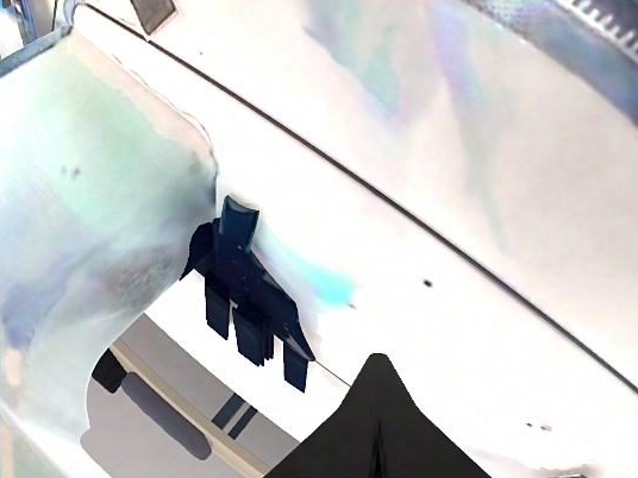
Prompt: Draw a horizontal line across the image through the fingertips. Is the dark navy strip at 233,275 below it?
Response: No.

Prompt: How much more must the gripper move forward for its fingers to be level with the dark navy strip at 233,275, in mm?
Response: ~144 mm.

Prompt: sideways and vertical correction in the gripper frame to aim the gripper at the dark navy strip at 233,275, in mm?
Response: 94 mm left and 52 mm down.

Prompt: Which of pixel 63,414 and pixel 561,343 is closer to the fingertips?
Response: Pixel 561,343.

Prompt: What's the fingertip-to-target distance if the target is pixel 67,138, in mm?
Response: ~187 mm.

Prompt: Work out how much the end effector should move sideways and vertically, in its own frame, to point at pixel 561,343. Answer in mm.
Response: 75 mm right and 26 mm down.

